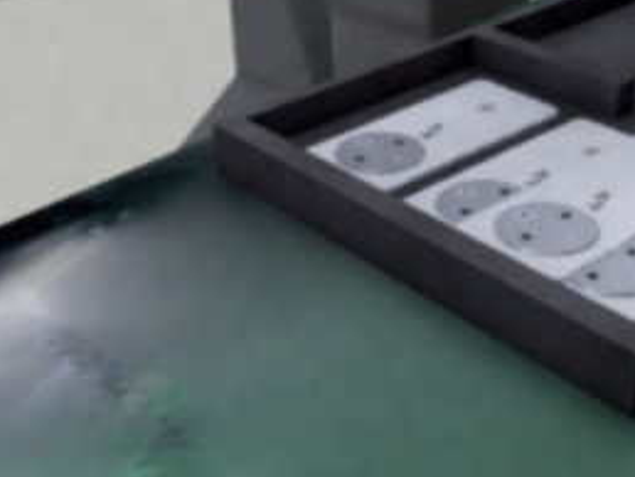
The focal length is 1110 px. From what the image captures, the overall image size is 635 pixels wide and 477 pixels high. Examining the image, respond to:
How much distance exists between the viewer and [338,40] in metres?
1.23

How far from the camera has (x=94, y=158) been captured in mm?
2320

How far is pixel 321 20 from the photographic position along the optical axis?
1359 millimetres

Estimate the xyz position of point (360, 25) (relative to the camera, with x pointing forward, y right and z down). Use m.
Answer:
(1.193, 0.047, -0.232)

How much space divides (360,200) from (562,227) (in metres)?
0.11

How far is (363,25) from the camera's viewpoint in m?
1.19

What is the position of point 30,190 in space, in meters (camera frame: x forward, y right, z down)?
(2.212, -0.569, -0.097)

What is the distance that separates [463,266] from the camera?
0.52m

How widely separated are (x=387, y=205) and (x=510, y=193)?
0.276 feet

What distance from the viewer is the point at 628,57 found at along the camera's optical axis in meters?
0.78

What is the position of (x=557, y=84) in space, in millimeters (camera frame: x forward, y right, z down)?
(719, 158, -101)

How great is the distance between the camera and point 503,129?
68.2cm

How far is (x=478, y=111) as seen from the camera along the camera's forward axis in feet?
2.31

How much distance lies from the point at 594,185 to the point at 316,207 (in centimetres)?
15.5

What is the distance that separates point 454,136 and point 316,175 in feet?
0.39

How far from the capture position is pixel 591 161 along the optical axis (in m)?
0.63
